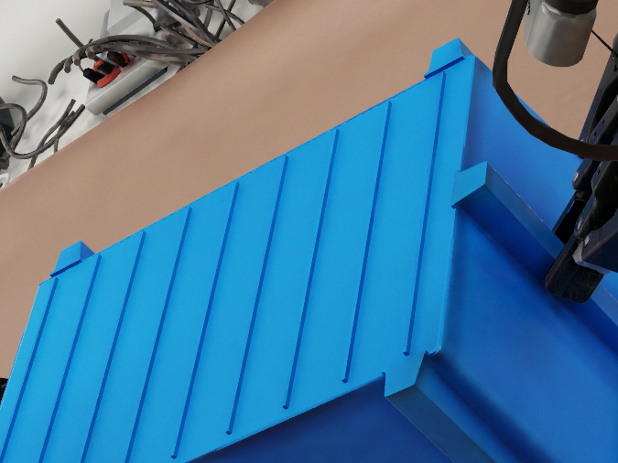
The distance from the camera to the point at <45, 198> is 5.8 feet.
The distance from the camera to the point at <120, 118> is 5.7 feet.
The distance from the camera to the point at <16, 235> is 5.8 feet.
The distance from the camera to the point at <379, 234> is 3.3 feet.
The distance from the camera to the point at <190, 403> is 3.4 feet.
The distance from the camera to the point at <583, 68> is 4.2 feet.
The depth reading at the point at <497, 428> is 3.1 feet.
